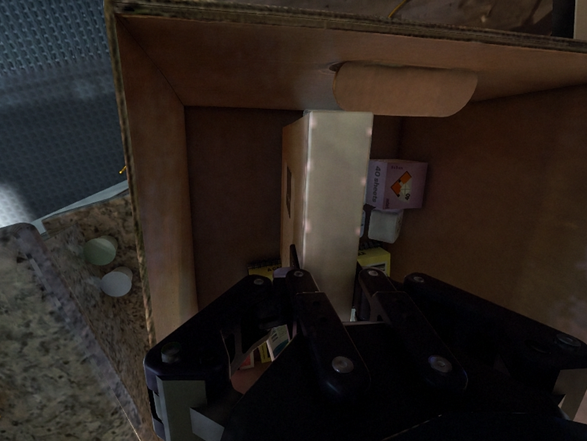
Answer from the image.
Measured point to point, the point at column 462, row 61 and the small white cube seen at column 383, row 227 are 0.252 m apart.
The scene depth at the small white cylinder seen at column 116, row 282 is 0.330 m.
Looking at the lilac box seen at column 409, row 182 and the point at column 446, row 11, what sits nearer the lens is the lilac box seen at column 409, row 182.
Seen from the camera, the small white cube seen at column 383, row 227 lies at a depth of 0.392 m.
From the camera's viewpoint, the farther of the point at column 462, row 61 and the flat brown parcel seen at column 314, row 143 is the point at column 462, row 61.
